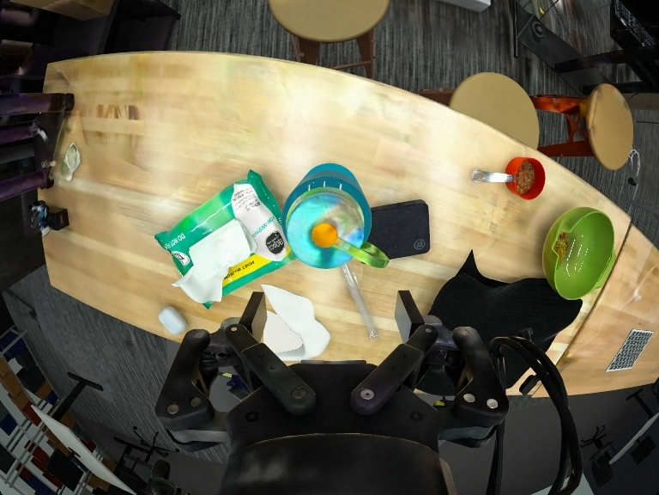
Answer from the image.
> how far away is the green bowl located at (593,250) from the camera in this shot
Tell me briefly.
Close to 422 mm.
> Compute the depth of the spot at pixel (504,243) in camera coordinates. Tell me briefly.
Somewhere near 466 mm.
> Relative to the spot at pixel (242,137), how far back does the spot at pixel (385,293) sit? Tell me briefly.
The spot at pixel (385,293) sits 97 mm further back.
> Ranking the spot at pixel (334,146) and the spot at pixel (112,291) by distance from the camera, which comes out farther? Tell me briefly.
The spot at pixel (112,291), by depth.
> What's the range from the camera to the spot at pixel (516,154)? Tell me briefly.
That's 404 mm.
> camera to the spot at pixel (112,59) distance pls
Tell me briefly.
Close to 340 mm.
